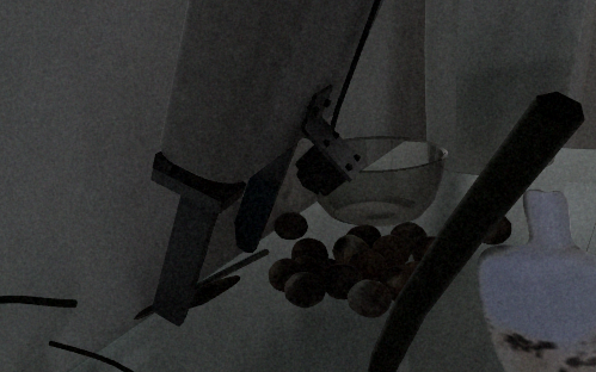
> Looking at this photo, is the white plastic trowel at pixel (553, 292) or pixel (401, 225) farther from where the picture was taken?
Pixel (401, 225).
> Estimate depth: pixel (544, 203).
45.9 centimetres.
> depth check: the clay pebble at pixel (373, 304) beyond pixel (270, 93)?
Yes.
> Pixel (284, 147) or pixel (241, 13), farther from camera?
Pixel (284, 147).
> Camera-to-pixel (210, 119) range?
22.9 centimetres.
> Estimate the real-world distance between the clay pebble at pixel (373, 304) and pixel (401, 225).
9.5 centimetres.
> I want to know how far pixel (547, 367) is from the camera.
26.8 centimetres.
> I'm wondering how far pixel (270, 93) is from the white plastic trowel at pixel (553, 292).
20.5 centimetres.
